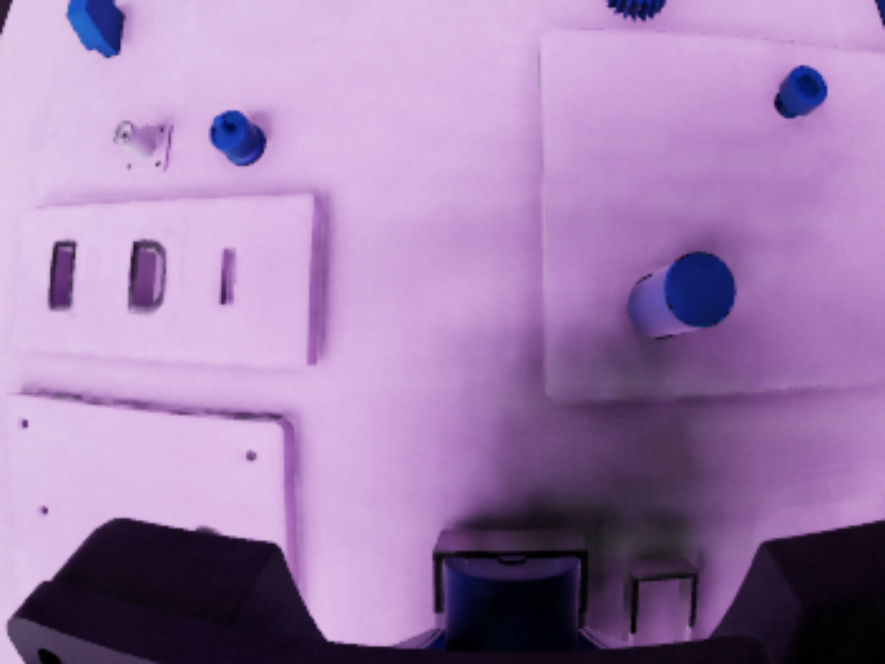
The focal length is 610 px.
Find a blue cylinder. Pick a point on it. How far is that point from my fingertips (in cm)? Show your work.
Where the fingertips would meet: at (509, 641), depth ≈ 13.4 cm
Blue cylinder: at (700, 285), depth ≈ 11.9 cm
Ahead = object depth - fingertip depth = 11.9 - 13.4 = -1.5 cm
Right of the fingertips ≈ 3.8 cm
Down from the fingertips ≈ -9.3 cm
Distance = √(ahead² + right² + down²) = √((-1.5)² + 3.8² + (-9.3)²) = 10.2 cm
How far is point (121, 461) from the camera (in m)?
0.156
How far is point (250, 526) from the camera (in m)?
0.152
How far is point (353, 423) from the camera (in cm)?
16.5
